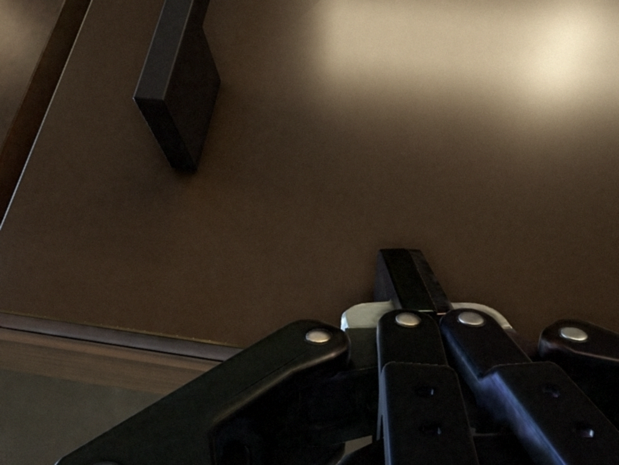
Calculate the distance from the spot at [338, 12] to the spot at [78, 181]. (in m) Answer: About 0.101 metres apart.
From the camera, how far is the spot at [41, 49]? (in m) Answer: It's roughly 0.235 metres from the lens.
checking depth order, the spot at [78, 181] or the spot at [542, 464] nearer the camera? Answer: the spot at [542, 464]
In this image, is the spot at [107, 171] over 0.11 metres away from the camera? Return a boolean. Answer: True
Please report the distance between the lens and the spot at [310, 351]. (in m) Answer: About 0.117 metres from the camera.
